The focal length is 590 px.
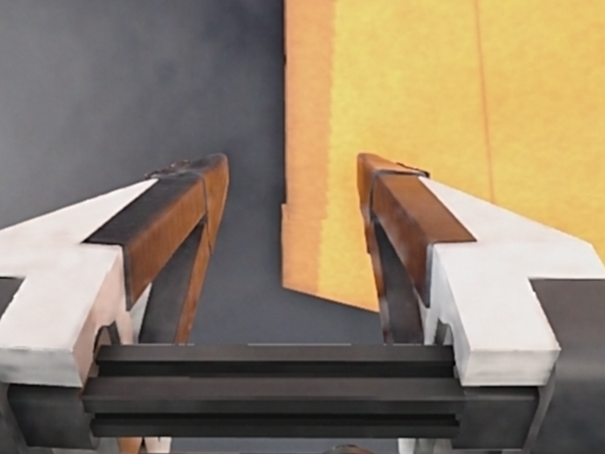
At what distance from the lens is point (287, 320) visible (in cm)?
23.1

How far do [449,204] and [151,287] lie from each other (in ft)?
0.221

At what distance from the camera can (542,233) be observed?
0.321 ft

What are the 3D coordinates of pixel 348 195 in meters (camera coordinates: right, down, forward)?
(0.015, -0.010, 0.195)

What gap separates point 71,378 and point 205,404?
1.8cm

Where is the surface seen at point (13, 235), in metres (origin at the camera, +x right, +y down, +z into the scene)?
(-0.047, 0.001, 0.094)

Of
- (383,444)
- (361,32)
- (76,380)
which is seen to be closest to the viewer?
(76,380)

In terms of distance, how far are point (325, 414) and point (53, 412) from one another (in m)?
0.039

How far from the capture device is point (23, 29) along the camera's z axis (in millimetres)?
195

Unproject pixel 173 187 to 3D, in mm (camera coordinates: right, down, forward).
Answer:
(-28, -9, 127)

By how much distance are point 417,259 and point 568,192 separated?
3.94 inches

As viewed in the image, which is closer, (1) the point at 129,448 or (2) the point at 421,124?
(1) the point at 129,448

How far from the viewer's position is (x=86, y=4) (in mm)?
187

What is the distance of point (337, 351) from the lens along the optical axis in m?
0.090

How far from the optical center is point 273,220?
0.211 m

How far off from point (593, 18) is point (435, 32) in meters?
0.041

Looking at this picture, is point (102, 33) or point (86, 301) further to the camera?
point (102, 33)

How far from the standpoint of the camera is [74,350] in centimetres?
7.6

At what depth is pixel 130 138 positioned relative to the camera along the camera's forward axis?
20.7 centimetres

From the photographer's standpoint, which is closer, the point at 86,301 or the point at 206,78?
the point at 86,301

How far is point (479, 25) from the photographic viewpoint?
0.161m

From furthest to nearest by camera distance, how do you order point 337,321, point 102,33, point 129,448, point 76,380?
point 337,321 > point 102,33 > point 129,448 > point 76,380

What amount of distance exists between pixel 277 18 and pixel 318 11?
1.5 cm
